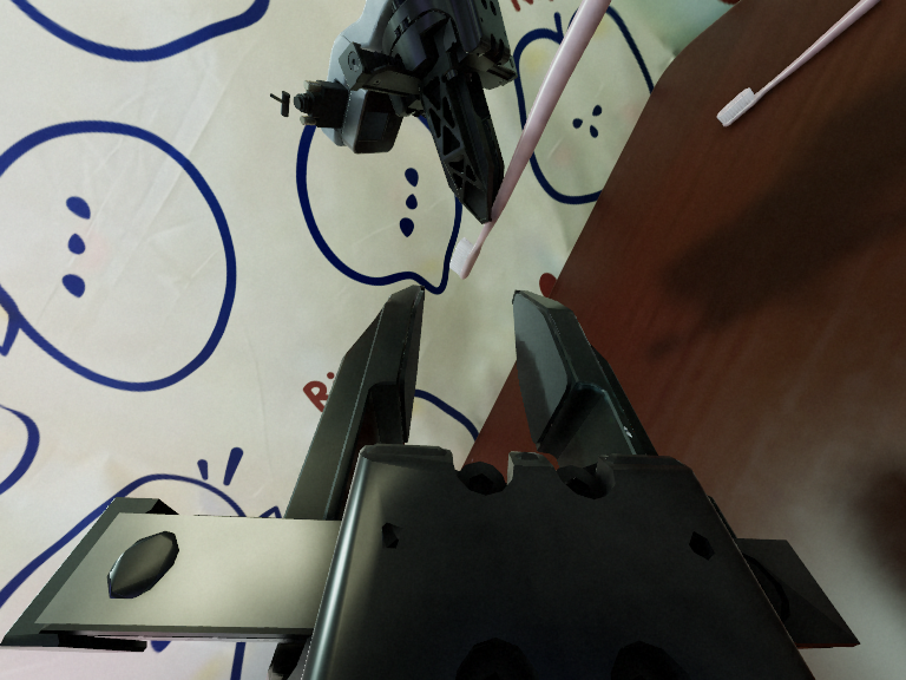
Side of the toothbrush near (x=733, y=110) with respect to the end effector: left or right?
Right
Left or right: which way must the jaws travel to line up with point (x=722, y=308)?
Right
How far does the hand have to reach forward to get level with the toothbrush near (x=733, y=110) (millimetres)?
About 278 mm
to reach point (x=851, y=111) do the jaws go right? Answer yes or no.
Yes
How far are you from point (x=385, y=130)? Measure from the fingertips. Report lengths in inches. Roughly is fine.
About 7 in
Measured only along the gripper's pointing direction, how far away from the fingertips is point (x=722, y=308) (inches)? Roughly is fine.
About 4 in
